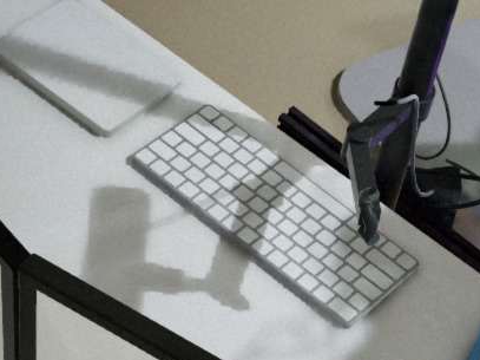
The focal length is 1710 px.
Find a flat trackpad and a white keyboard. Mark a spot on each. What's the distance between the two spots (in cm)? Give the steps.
Flat trackpad: at (77, 79), depth ≈ 170.0 cm
White keyboard: at (328, 267), depth ≈ 161.1 cm
Offset across the image ≈ 31.3 cm
Depth offset = 170.0 − 161.1 = 8.9 cm
Straight-line distance = √(offset across the image² + depth offset²) = √(31.3² + 8.9²) = 32.5 cm
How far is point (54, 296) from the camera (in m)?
0.871
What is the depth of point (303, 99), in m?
2.019
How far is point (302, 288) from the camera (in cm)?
158.7
